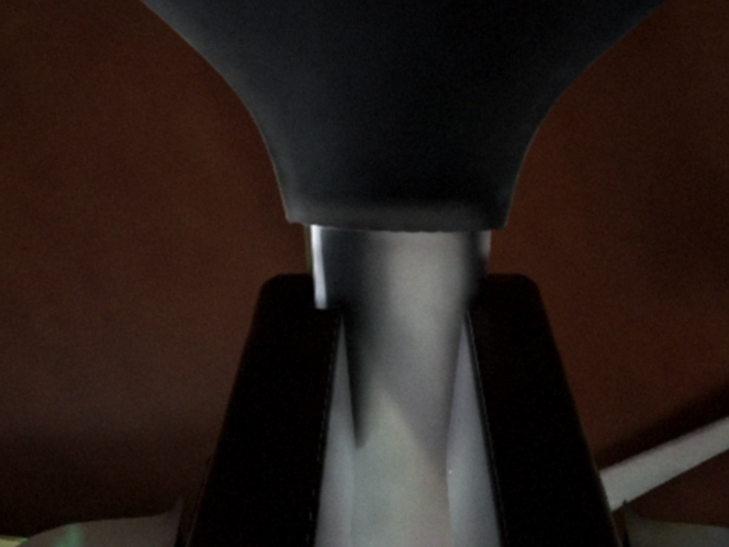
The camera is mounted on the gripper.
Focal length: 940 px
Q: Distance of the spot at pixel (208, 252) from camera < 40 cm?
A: Yes
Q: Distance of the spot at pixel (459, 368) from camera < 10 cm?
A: Yes
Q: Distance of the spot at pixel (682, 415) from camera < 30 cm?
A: Yes
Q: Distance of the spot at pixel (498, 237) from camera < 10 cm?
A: No
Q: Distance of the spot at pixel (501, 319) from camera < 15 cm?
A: Yes
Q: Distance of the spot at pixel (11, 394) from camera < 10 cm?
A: No
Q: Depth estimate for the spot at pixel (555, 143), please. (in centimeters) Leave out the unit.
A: 16.5
